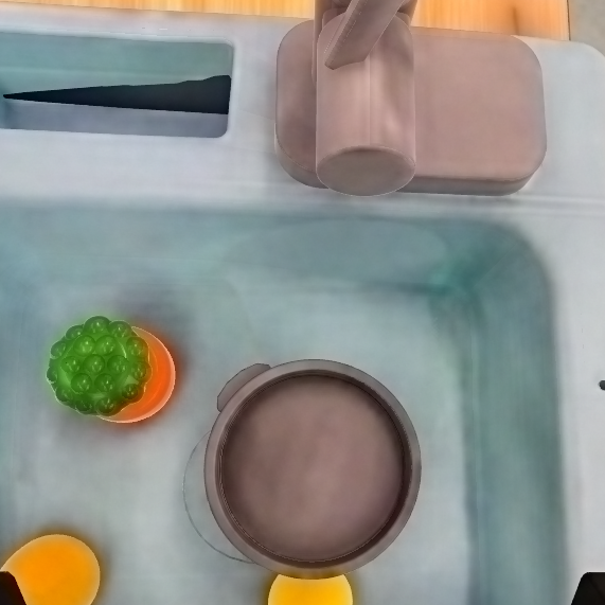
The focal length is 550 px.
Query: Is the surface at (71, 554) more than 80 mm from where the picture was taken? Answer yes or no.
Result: Yes
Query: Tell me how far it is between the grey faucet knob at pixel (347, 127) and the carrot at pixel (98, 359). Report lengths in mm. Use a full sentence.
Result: The distance of the grey faucet knob at pixel (347, 127) from the carrot at pixel (98, 359) is about 110 mm.
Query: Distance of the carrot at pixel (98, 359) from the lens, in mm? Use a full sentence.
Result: The carrot at pixel (98, 359) sits 186 mm from the camera.
